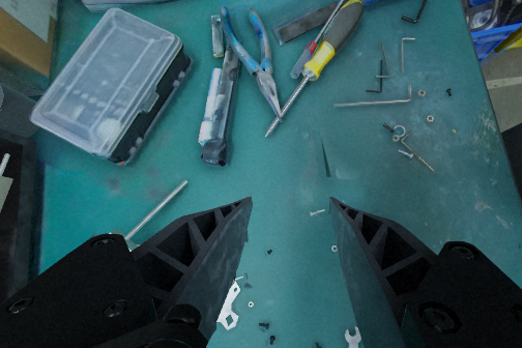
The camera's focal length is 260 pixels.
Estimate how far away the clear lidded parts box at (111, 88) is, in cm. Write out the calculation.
Real size ≈ 15.4 cm
Endpoints: (74, 145), (155, 24)
Size in the image = √((155 − 74)² + (145 − 24)²) = 146 px
Depth = focal length × real size ÷ size in the image = 260 × 15.4 ÷ 146 = 27.4 cm
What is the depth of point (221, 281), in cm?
7.7
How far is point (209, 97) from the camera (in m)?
0.31
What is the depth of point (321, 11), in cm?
33.7
